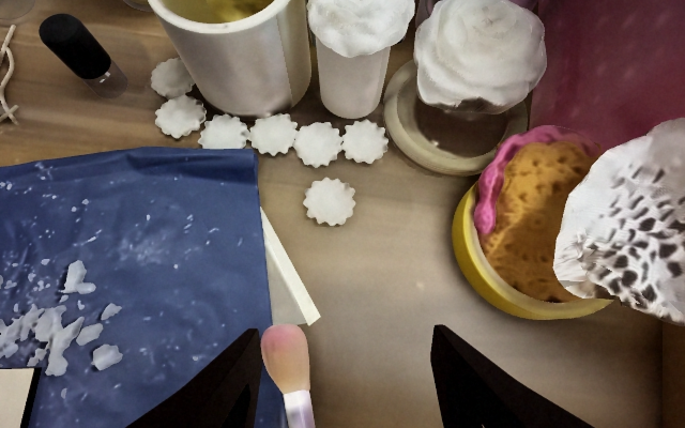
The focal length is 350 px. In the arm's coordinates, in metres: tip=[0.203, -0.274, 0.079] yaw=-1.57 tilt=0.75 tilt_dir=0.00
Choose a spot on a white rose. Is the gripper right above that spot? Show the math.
White rose: at (481, 72)
Where the gripper would land: (343, 337)
Offset right in the picture ≈ 0.072 m
Offset up in the picture ≈ 0.126 m
Picture right, in the arm's axes = (cos(yaw), sin(yaw)) = (cos(-1.57), sin(-1.57)) = (0.001, -1.000)
Picture up, in the arm's axes = (-sin(yaw), cos(yaw)) = (1.000, 0.001)
Move = offset right · picture right + offset up · picture up = 0.072 · (0.001, -1.000) + 0.126 · (1.000, 0.001) = (0.126, -0.072) m
Target = tip + move = (0.203, -0.274) + (0.126, -0.072) = (0.329, -0.346) m
Distance to move = √(0.126² + (-0.072)²) = 0.145 m
Lined up (within 0.02 m)? 0.145 ≥ 0.02, so no
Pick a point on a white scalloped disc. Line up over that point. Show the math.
White scalloped disc: at (330, 199)
Where the gripper would land: (343, 337)
Offset right in the picture ≈ -0.006 m
Offset up in the picture ≈ 0.078 m
Picture right, in the arm's axes = (cos(yaw), sin(yaw)) = (cos(-1.57), sin(-1.57)) = (0.001, -1.000)
Picture up, in the arm's axes = (-sin(yaw), cos(yaw)) = (1.000, 0.001)
Move = offset right · picture right + offset up · picture up = -0.006 · (0.001, -1.000) + 0.078 · (1.000, 0.001) = (0.078, 0.006) m
Target = tip + move = (0.203, -0.274) + (0.078, 0.006) = (0.281, -0.268) m
Distance to move = √(0.078² + 0.006²) = 0.078 m
Already lined up (within 0.02 m)? 0.078 ≥ 0.02, so no
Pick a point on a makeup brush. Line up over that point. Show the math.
Makeup brush: at (284, 360)
Where the gripper would land: (343, 337)
Offset right in the picture ≈ -0.029 m
Offset up in the picture ≈ -0.010 m
Picture right, in the arm's axes = (cos(yaw), sin(yaw)) = (cos(-1.57), sin(-1.57)) = (0.001, -1.000)
Picture up, in the arm's axes = (-sin(yaw), cos(yaw)) = (1.000, 0.001)
Move = offset right · picture right + offset up · picture up = -0.029 · (0.001, -1.000) + (-0.010) · (1.000, 0.001) = (-0.010, 0.029) m
Target = tip + move = (0.203, -0.274) + (-0.010, 0.029) = (0.193, -0.245) m
Distance to move = √((-0.010)² + 0.029²) = 0.031 m
Already lined up (within 0.02 m)? 0.031 ≥ 0.02, so no
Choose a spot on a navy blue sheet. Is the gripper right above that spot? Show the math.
Navy blue sheet: at (212, 224)
Where the gripper would land: (343, 337)
Offset right in the picture ≈ -0.076 m
Offset up in the picture ≈ 0.065 m
Picture right, in the arm's axes = (cos(yaw), sin(yaw)) = (cos(-1.57), sin(-1.57)) = (0.001, -1.000)
Picture up, in the arm's axes = (-sin(yaw), cos(yaw)) = (1.000, 0.001)
Move = offset right · picture right + offset up · picture up = -0.076 · (0.001, -1.000) + 0.065 · (1.000, 0.001) = (0.065, 0.076) m
Target = tip + move = (0.203, -0.274) + (0.065, 0.076) = (0.268, -0.198) m
Distance to move = √(0.065² + 0.076²) = 0.100 m
Lined up (within 0.02 m)? 0.100 ≥ 0.02, so no
